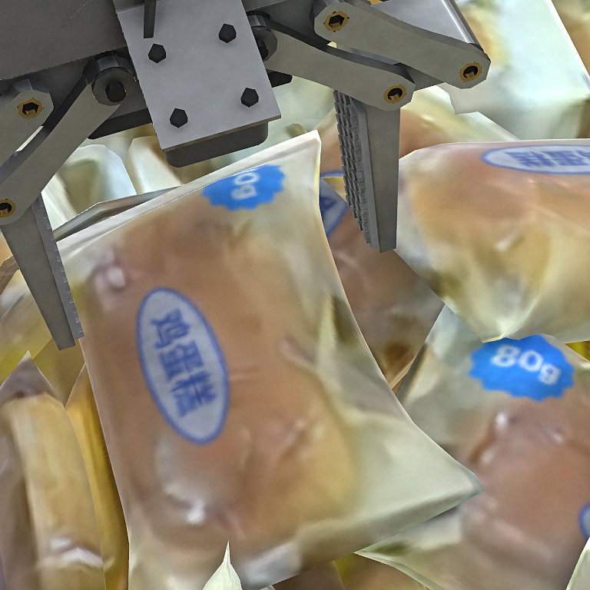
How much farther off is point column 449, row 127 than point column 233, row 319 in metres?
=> 0.100 m
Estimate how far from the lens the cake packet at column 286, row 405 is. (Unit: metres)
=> 0.477 m
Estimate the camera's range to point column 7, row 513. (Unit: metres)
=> 0.552 m
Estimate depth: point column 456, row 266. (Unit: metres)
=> 0.521 m
